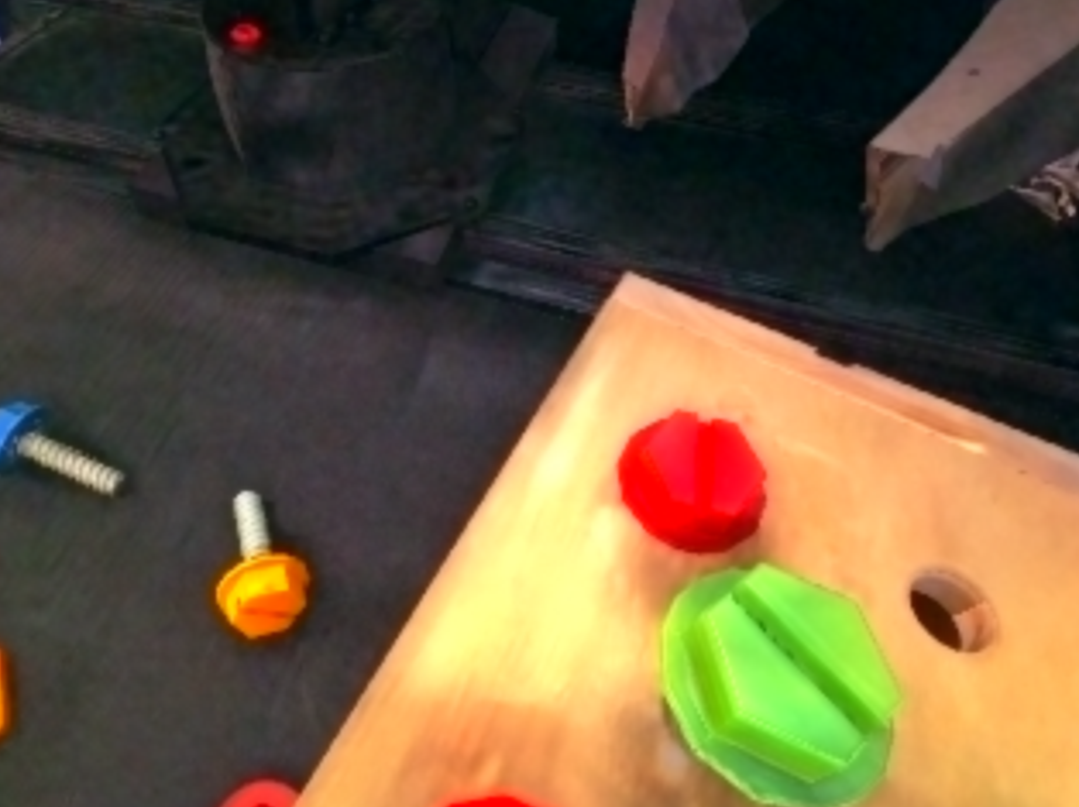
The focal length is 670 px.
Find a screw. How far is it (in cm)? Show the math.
Pixel: (671, 465)
Edge pixels: (656, 422), (731, 547)
Span in pixels = √((731 - 656)² + (547 - 422)²) = 146 px
True span ≈ 3.1 cm
Depth = focal length × true span / span in pixels = 670 × 3.1 / 146 = 14.2 cm
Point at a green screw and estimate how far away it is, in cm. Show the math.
Pixel: (792, 647)
Edge pixels: (738, 785), (819, 583)
Span in pixels = √((819 - 738)² + (785 - 583)²) = 218 px
True span ≈ 3.1 cm
Depth = focal length × true span / span in pixels = 670 × 3.1 / 218 = 9.5 cm
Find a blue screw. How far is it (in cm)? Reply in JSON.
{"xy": [15, 444], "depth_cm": 28.6}
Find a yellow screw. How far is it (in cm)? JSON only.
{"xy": [262, 606], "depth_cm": 24.1}
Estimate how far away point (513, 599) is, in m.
0.144
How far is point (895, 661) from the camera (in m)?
0.136
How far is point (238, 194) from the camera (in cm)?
36.2
